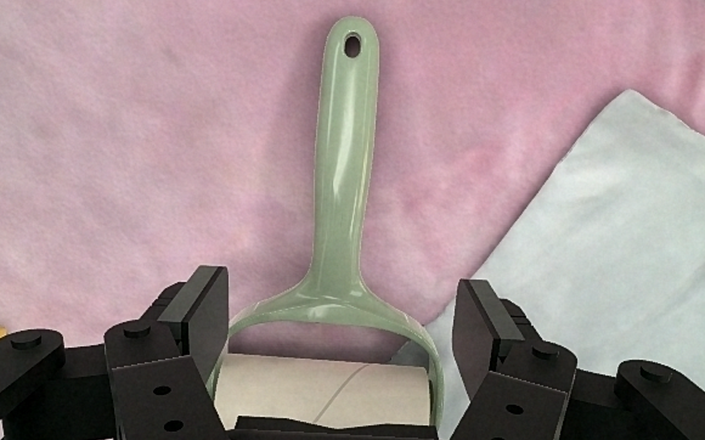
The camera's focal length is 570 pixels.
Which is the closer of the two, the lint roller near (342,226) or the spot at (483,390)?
The spot at (483,390)
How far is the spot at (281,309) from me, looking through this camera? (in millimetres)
Roughly 248 millimetres
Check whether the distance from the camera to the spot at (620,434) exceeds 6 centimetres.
Yes
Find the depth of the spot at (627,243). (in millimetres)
Roughly 275 millimetres
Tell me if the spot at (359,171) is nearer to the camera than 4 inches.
No
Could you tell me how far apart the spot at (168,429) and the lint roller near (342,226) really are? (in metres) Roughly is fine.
Roughly 0.17 metres
